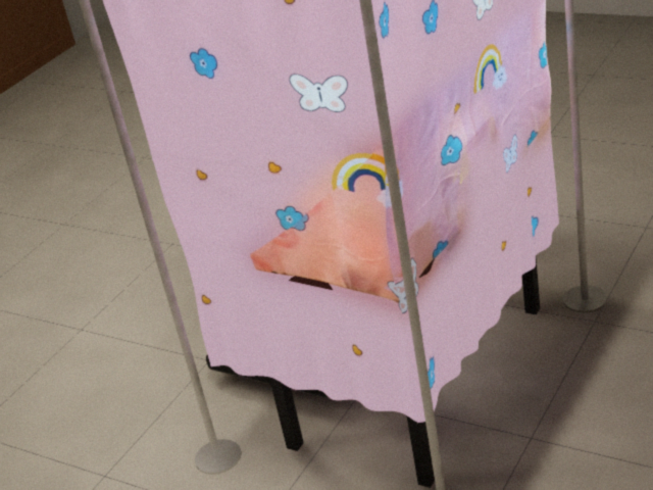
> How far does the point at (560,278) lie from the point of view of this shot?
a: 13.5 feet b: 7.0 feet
a: 13.5 feet
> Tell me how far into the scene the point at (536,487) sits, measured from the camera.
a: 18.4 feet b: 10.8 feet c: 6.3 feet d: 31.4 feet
b: 10.8 feet
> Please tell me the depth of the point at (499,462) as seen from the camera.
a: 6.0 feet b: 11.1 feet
b: 11.1 feet
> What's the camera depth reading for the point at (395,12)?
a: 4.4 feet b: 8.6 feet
b: 8.6 feet
